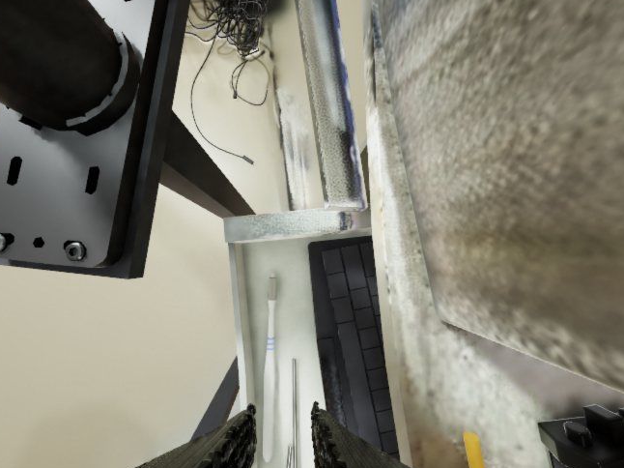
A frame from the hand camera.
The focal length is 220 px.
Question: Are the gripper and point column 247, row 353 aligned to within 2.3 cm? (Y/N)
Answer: N

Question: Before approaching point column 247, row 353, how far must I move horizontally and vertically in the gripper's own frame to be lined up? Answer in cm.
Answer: 4.1 cm left; 1.4 cm down

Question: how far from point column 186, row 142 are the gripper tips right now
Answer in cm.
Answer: 21.8 cm

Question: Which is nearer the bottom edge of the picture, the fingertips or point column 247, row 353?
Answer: the fingertips

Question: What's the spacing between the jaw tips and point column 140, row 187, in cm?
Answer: 14.2 cm

